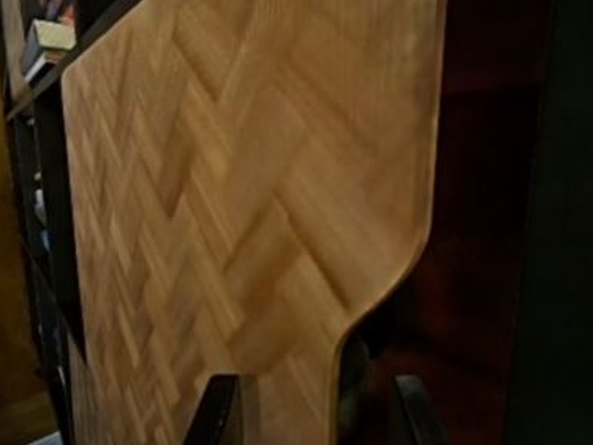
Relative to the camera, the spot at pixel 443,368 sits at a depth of 39.0 centimeters.
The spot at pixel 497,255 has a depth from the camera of 35.5 centimeters.
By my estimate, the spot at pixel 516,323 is 6.4 centimeters from the camera.
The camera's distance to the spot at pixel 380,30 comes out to 5.9 centimeters.
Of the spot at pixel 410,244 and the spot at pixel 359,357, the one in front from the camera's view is the spot at pixel 410,244.
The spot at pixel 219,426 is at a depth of 6.9 centimeters.
